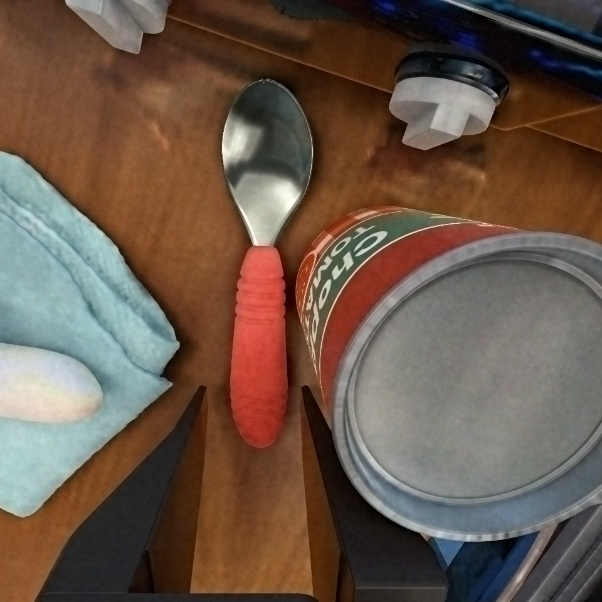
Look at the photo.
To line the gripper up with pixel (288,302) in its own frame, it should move 1.4cm right and 3.7cm up.
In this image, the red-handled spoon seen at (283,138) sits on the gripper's right.
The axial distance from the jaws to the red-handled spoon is 1.0cm.
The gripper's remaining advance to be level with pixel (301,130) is 0.6cm.
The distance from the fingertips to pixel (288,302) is 4.1cm.
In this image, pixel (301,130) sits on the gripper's right.
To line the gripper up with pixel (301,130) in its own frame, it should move 1.7cm right and 9.9cm up.
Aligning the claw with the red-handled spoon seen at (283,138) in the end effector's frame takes 1.1cm right and 9.7cm up.
